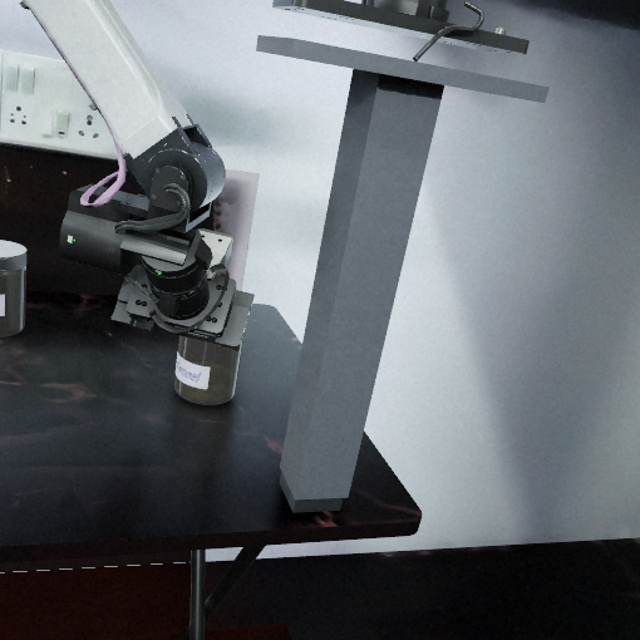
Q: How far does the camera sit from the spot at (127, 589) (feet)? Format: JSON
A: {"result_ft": 5}
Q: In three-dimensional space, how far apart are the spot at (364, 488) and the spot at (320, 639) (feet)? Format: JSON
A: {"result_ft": 3}
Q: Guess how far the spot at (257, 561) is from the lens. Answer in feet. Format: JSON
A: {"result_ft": 5}
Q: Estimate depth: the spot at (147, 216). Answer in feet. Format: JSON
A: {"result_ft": 2}
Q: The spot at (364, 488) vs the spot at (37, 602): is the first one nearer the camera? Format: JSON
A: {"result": true}
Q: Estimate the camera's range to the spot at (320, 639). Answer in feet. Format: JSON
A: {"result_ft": 5}
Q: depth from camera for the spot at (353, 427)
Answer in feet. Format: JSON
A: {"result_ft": 2}
